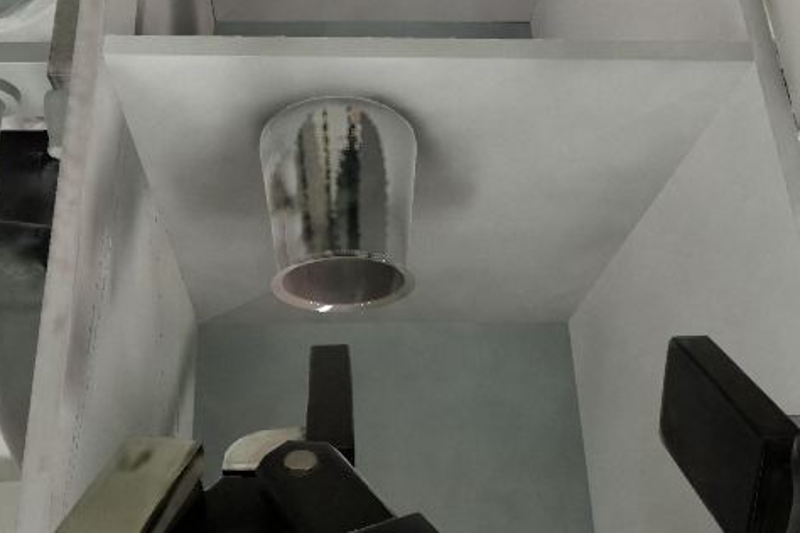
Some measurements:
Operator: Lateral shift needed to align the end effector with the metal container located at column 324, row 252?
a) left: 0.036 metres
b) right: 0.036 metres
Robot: a) left: 0.036 metres
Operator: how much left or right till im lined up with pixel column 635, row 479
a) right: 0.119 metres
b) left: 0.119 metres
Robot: a) right: 0.119 metres
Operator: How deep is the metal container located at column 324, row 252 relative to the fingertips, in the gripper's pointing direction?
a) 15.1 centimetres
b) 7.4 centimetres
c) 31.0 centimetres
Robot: a) 15.1 centimetres
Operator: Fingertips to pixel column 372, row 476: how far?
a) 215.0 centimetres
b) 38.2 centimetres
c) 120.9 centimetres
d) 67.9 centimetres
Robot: b) 38.2 centimetres
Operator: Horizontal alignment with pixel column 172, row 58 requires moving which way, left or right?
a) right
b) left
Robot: b) left
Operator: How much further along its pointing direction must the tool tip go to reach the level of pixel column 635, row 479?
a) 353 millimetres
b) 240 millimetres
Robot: b) 240 millimetres
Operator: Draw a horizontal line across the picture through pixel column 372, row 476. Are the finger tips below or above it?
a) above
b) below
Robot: a) above
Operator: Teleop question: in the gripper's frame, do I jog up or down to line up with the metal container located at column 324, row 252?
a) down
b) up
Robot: a) down
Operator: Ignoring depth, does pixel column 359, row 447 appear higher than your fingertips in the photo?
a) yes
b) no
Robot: b) no
